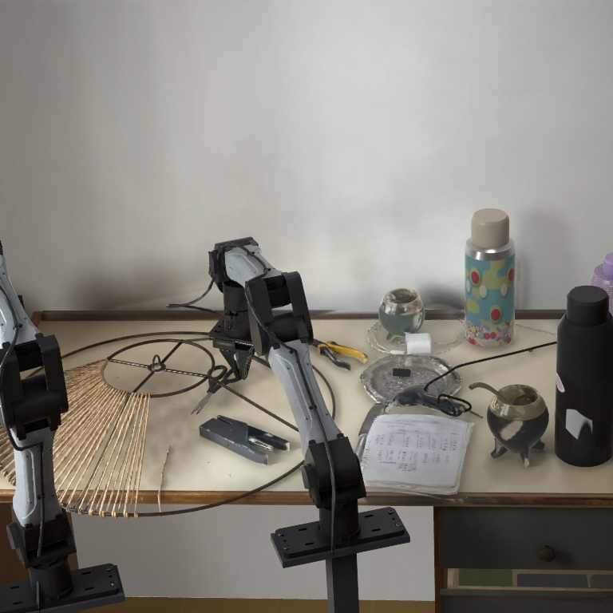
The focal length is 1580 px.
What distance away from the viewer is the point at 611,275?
2.805 metres

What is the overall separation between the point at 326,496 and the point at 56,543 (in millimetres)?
424

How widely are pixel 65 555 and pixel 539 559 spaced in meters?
0.805

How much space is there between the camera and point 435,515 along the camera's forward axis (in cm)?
266.6

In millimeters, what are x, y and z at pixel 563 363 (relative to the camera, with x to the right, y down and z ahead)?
(422, 94, 2594)

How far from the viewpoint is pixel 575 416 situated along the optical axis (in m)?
2.621

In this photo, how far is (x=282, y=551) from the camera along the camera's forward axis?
248.7 cm

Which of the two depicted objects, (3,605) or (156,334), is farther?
(156,334)

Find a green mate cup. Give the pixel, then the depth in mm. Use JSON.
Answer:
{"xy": [409, 310], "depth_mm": 3035}

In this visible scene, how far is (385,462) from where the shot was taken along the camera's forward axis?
268.7 cm

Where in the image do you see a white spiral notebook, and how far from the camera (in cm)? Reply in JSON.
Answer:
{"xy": [395, 457], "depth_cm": 269.9}

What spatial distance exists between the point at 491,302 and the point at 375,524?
24.55 inches

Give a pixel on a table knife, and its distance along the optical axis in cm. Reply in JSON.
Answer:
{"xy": [361, 444], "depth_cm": 273.4}

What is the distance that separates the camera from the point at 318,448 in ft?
8.132

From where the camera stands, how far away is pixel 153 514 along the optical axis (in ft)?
8.531

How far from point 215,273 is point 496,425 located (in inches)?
22.34

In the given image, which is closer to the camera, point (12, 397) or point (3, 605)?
point (12, 397)

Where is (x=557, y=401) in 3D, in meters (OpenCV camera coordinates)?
(0.420, 0.159, 2.646)

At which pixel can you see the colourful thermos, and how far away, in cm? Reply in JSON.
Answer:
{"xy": [485, 327], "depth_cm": 301.4}

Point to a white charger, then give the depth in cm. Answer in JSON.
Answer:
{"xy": [421, 345], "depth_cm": 302.2}

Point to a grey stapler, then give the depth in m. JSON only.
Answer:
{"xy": [242, 434], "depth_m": 2.769}

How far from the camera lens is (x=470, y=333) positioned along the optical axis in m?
3.042
